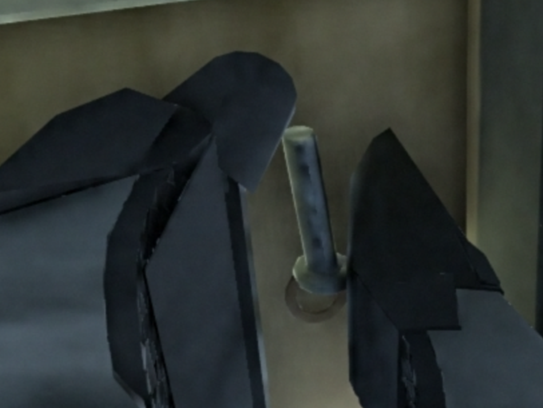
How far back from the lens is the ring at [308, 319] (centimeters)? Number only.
16

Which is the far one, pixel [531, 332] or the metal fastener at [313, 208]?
metal fastener at [313, 208]

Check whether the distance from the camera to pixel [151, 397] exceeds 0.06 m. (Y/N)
Y.

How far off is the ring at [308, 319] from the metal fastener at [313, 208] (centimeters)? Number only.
4

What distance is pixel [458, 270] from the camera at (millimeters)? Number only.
109

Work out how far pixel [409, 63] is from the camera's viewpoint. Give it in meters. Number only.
0.15

